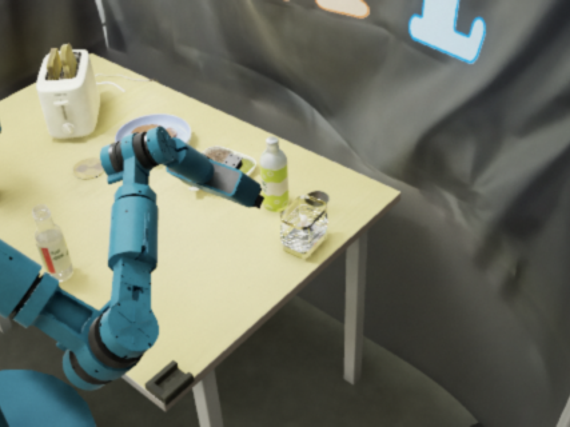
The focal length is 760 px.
Estimate the distance between the camera and the green soda bottle at pixel x=275, y=175.
Estimated at 1.76 m.
How far does the silver wire utensil holder at pixel x=289, y=246 lie from the point of view of this shot?
1.74 m.
Q: distance between the green soda bottle at pixel x=275, y=175 and the round coaster at pixel x=90, y=166?
~0.56 m
which one is more distant the clear bottle at pixel x=51, y=234 or the round coaster at pixel x=90, y=166
The round coaster, by depth.
How far into the scene is the white toaster at pixel x=82, y=102, counting from the camera?
2.03 m.
